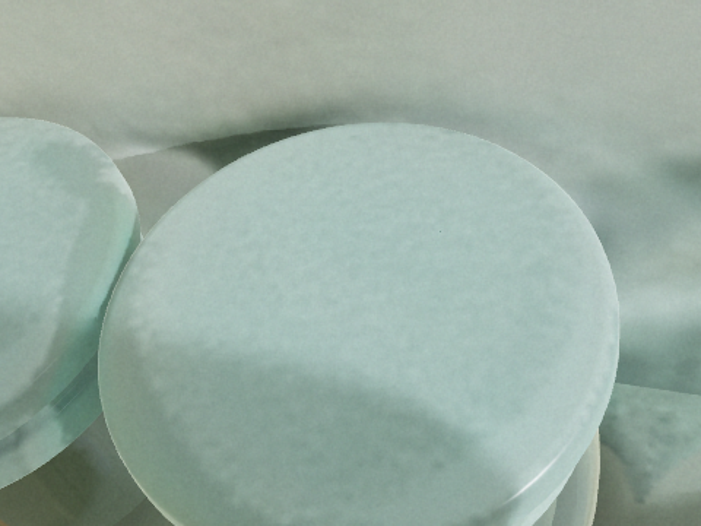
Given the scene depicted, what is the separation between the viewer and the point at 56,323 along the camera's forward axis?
143 millimetres

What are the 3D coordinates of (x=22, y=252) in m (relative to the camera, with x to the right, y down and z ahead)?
(-0.062, -0.002, 0.154)

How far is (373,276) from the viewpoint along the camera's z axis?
0.14 m

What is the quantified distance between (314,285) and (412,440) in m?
0.03

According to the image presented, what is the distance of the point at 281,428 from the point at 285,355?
0.49 inches

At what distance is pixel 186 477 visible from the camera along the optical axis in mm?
121

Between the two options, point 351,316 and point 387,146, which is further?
point 387,146

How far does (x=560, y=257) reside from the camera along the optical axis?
133mm

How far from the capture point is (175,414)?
0.13m

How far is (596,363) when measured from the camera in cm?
12.1

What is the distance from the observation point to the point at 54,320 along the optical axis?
143mm

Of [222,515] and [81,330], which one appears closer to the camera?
[222,515]

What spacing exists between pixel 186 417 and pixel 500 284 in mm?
53

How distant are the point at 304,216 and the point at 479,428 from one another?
5.1 cm

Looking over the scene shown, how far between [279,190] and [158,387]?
0.143ft

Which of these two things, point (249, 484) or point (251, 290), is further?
point (251, 290)

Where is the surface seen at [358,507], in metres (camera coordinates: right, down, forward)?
(0.001, 0.033, 0.114)

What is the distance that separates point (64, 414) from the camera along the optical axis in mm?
149

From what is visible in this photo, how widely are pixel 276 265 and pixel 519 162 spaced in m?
0.05

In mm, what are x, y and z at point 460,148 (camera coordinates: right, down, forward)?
(20, -21, 152)

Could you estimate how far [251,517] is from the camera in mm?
115
